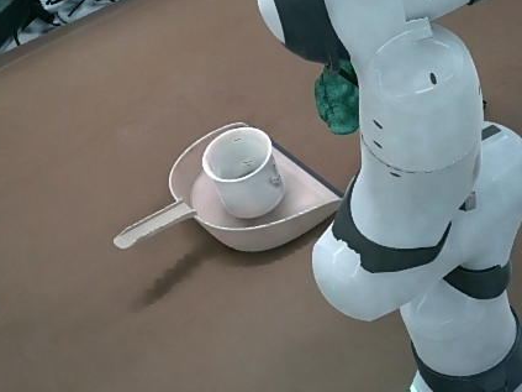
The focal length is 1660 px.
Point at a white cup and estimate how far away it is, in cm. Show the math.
Location: (262, 181)
Endpoints: (225, 132), (267, 211)
Apparent span = sqrt((267 - 225)**2 + (211 - 132)**2) = 89 px
Actual span ~ 12.0 cm
Distance from the camera = focal length * actual span / apparent span = 1660 * 12.0 / 89 = 223.8 cm
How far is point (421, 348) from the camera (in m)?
1.745
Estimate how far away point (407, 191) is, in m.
1.493
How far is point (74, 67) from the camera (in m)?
2.545
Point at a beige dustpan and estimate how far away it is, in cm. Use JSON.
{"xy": [315, 194], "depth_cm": 221.1}
